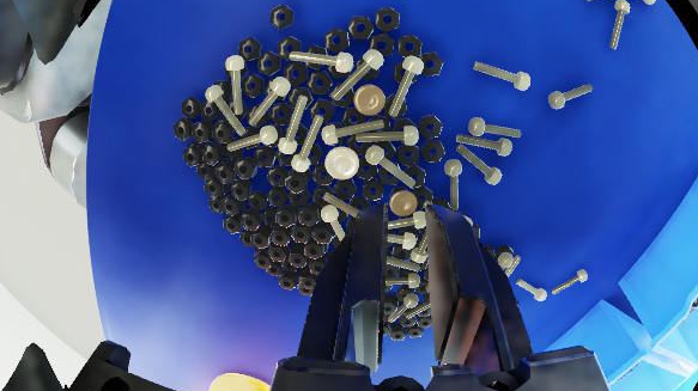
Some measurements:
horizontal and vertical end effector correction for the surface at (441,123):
Right by 1.1 cm, then up by 2.9 cm
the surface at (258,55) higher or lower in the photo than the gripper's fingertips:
Higher
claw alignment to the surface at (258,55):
Left by 5.0 cm, then up by 5.2 cm
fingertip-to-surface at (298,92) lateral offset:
Left by 3.6 cm
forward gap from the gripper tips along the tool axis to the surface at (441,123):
1.0 cm
